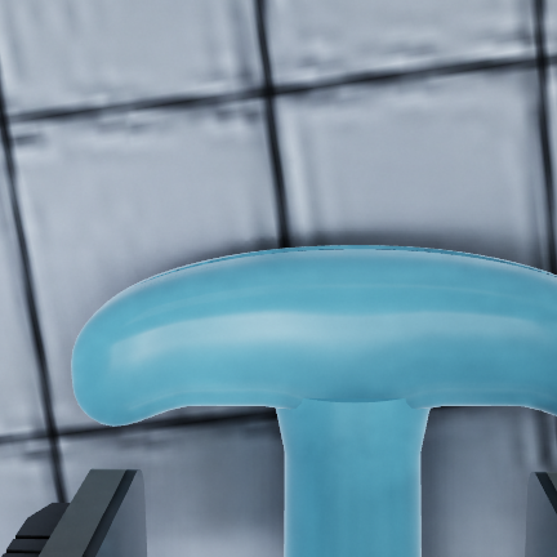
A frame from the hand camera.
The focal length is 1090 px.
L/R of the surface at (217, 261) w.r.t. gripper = left
